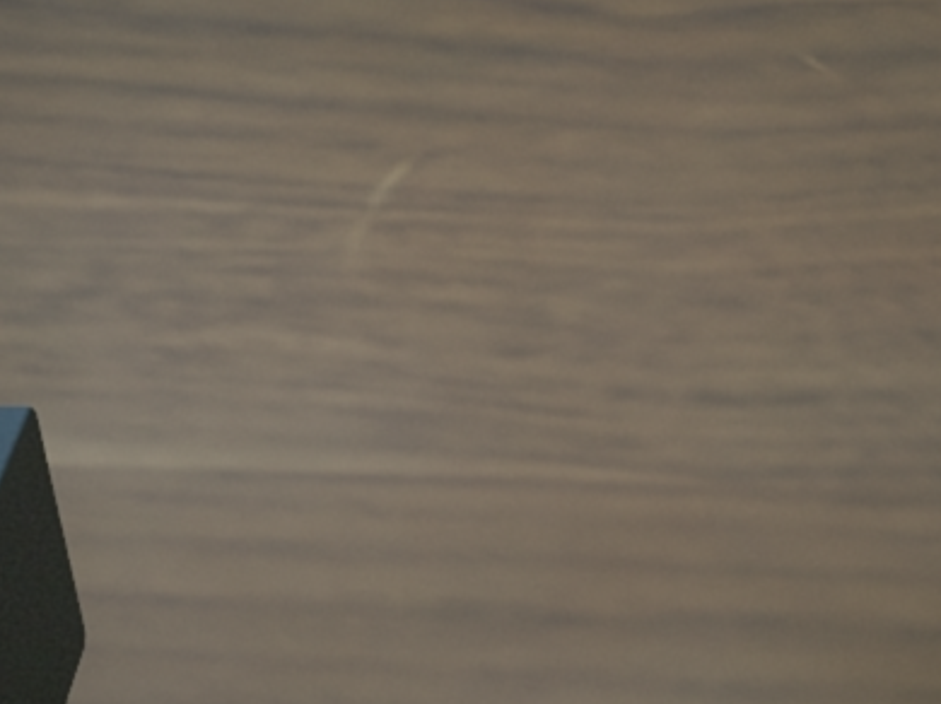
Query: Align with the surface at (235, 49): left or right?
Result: Left.
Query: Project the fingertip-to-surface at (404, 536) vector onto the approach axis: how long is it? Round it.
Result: Roughly 6 centimetres ahead of the tips.
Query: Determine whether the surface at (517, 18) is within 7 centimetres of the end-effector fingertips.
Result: no
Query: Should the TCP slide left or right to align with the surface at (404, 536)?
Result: That's left.
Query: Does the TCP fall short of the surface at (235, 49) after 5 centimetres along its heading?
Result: yes
